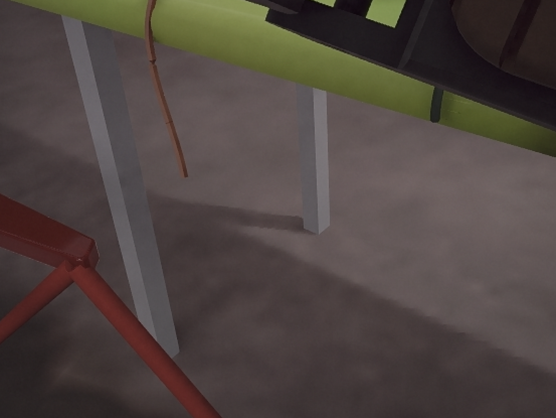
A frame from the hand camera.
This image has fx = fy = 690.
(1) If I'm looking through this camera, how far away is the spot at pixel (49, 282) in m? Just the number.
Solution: 0.685
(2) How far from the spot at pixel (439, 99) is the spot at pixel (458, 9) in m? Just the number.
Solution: 0.307
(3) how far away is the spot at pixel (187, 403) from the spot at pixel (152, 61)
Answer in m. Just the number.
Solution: 0.376
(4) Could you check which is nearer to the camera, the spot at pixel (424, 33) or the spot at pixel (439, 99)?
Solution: spot at pixel (424, 33)
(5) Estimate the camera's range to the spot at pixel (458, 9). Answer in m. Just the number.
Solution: 0.037
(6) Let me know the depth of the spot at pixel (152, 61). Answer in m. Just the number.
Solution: 0.469
